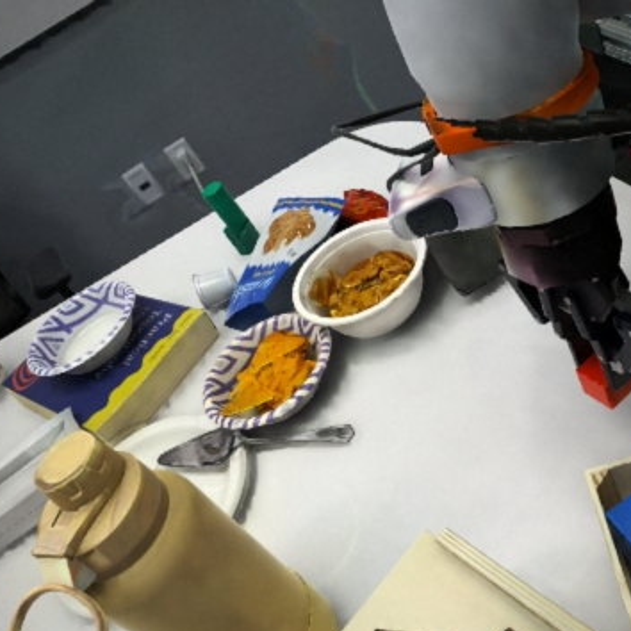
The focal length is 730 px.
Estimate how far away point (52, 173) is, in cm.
201.7
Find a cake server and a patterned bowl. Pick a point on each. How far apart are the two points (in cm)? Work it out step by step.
Cake server: at (207, 451), depth ~ 73.5 cm
Patterned bowl: at (75, 341), depth ~ 92.9 cm
Offset across the image ~ 24.4 cm
Depth offset = 92.9 - 73.5 = 19.4 cm
Straight-line distance = sqrt(offset across the image**2 + depth offset**2) = sqrt(24.4**2 + 19.4**2) = 31.2 cm
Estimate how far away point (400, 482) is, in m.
0.633
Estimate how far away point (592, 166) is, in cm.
38.0
